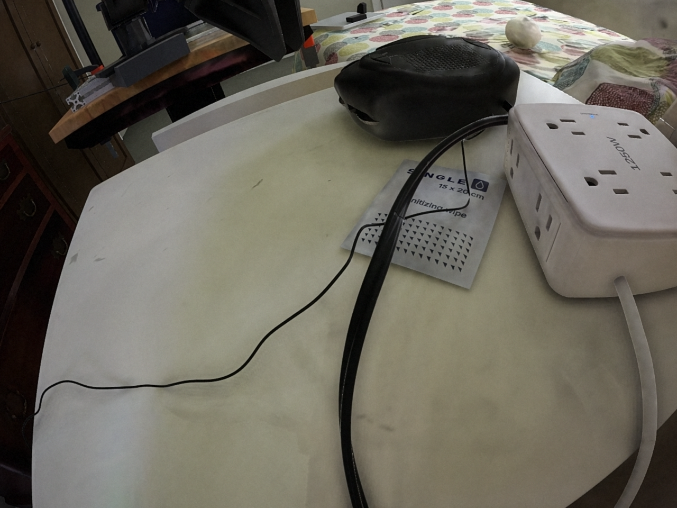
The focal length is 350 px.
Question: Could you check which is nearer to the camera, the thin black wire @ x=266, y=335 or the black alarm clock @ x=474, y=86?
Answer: The thin black wire.

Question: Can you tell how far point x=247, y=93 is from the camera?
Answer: ~46.8 centimetres.

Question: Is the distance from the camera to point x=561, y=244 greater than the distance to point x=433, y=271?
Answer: No.

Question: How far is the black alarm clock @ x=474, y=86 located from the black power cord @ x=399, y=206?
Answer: ~12.4 centimetres.

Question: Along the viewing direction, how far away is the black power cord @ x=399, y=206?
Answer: ~12.3 centimetres.

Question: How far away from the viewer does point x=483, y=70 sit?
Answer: ~18.8 centimetres.

